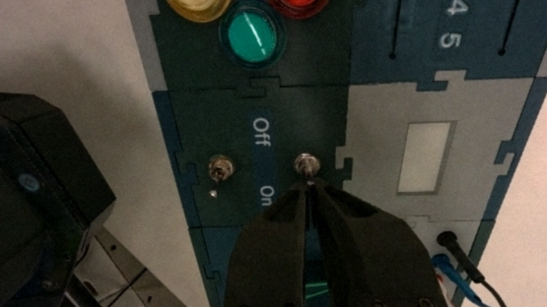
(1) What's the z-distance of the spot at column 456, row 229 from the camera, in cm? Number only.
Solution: 16.7
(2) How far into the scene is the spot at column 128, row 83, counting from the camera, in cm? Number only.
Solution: 21.9
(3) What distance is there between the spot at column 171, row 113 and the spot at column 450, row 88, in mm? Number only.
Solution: 158
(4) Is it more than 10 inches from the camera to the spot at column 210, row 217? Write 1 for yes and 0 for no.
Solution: 0
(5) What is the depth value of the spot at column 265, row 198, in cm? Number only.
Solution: 16.6
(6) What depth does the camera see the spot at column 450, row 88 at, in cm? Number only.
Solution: 12.2
